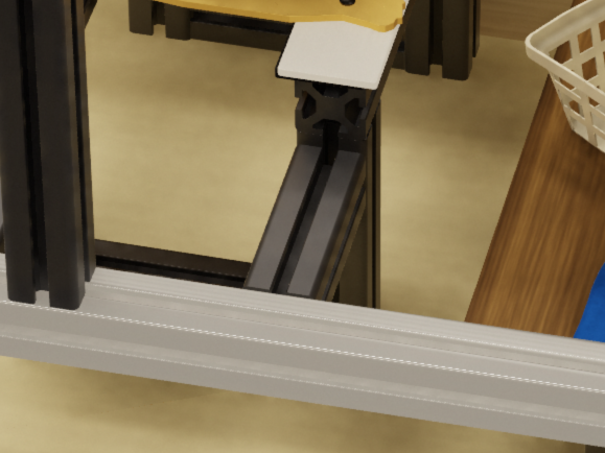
viewer distance to pixel (310, 157) (meters): 2.7
depth at pixel (496, 268) (meters): 2.7
spatial distance pixel (551, 171) to pixel (496, 268) (meters): 0.1
lens-to-pixel (551, 171) distance (meters): 2.7
range to pixel (54, 124) (meters): 2.5
